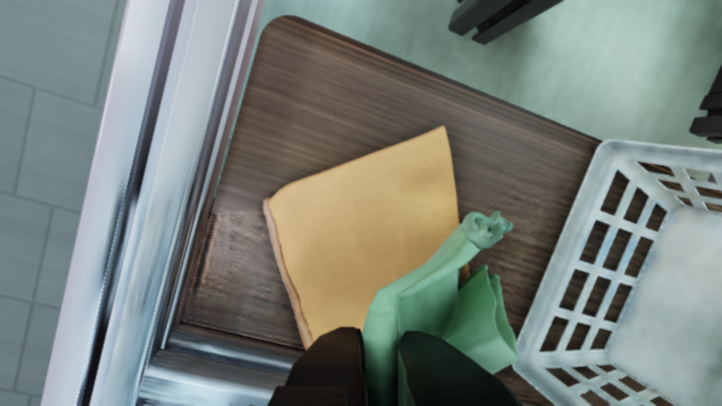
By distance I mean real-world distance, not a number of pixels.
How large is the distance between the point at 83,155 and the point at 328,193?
1093 mm

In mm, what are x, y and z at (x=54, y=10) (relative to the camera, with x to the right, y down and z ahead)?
(-794, -497, 889)

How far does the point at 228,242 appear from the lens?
0.185 m

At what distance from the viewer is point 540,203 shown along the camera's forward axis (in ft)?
0.666

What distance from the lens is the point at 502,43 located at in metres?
0.312

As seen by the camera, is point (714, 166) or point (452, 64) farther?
point (452, 64)

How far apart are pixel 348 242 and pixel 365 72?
0.296ft

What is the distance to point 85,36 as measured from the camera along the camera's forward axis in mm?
907

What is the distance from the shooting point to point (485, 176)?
0.196 m

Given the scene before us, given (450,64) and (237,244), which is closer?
(237,244)

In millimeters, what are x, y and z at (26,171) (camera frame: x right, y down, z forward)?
(-923, -87, 949)

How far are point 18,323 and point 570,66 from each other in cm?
148.3

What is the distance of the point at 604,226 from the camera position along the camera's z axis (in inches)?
8.31

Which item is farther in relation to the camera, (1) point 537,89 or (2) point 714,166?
(1) point 537,89

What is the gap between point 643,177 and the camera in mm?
199

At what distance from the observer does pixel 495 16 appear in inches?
10.81

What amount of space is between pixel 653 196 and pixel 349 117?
0.189 m
